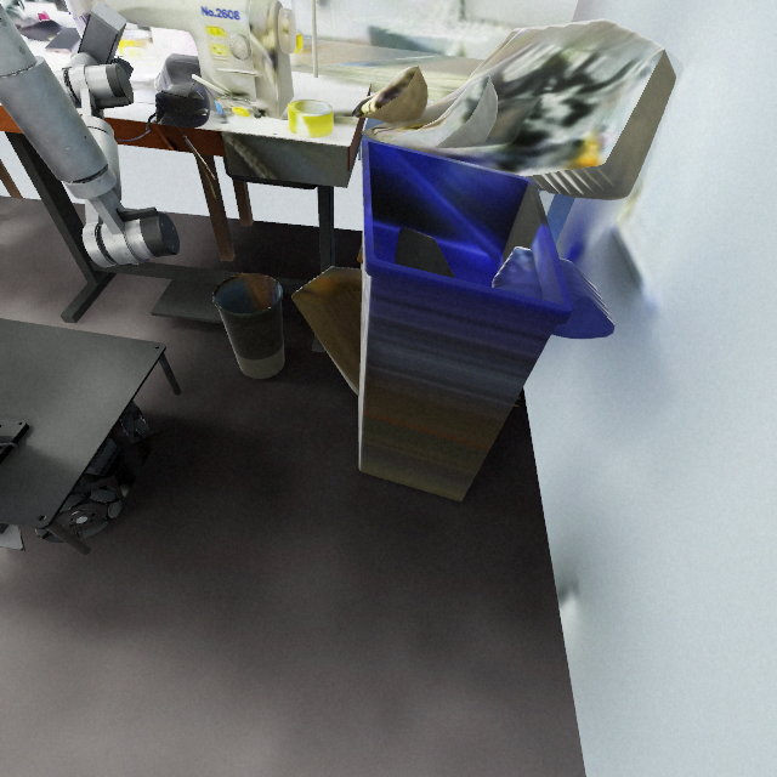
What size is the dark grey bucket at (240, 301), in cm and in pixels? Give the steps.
Physical size ~ 35.0 cm
Opposite edges: (246, 273), (250, 377)
Size in the image = sqrt((250 - 246)**2 + (377 - 273)**2) = 104 px
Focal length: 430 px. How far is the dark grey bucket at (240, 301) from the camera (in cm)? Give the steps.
Depth = focal length * physical size / size in the image = 430 * 35.0 / 104 = 144.7 cm
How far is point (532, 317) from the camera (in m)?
0.712
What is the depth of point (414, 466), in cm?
119.8
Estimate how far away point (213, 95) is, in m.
1.093
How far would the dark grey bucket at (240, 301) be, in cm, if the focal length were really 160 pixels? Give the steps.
Depth = focal length * physical size / size in the image = 160 * 35.0 / 104 = 53.8 cm
